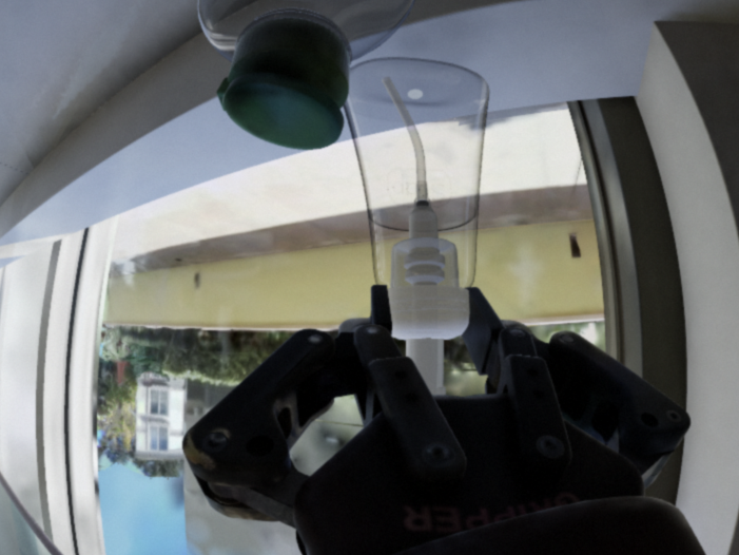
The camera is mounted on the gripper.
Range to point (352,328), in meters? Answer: roughly 0.134 meters
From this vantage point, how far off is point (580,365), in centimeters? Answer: roughly 11.1 centimeters
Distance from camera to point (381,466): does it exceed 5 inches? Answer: no
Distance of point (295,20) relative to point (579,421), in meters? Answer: roughly 0.143 meters
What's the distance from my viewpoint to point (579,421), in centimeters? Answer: roughly 11.1 centimeters
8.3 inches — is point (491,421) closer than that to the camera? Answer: yes
